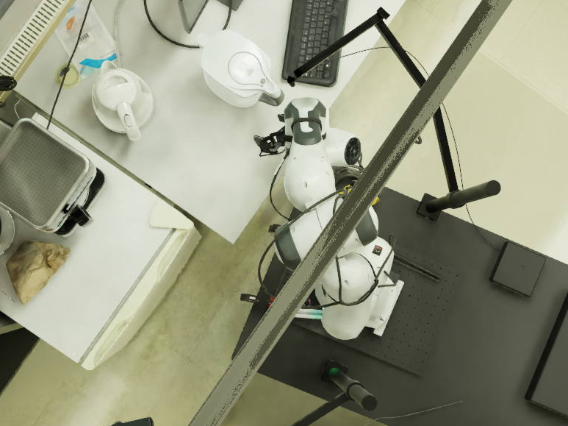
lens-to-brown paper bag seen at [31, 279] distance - 2.60 meters
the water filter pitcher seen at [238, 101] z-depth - 2.72 meters
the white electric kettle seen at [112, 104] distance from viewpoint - 2.60 meters
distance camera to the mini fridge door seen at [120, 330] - 2.70 meters
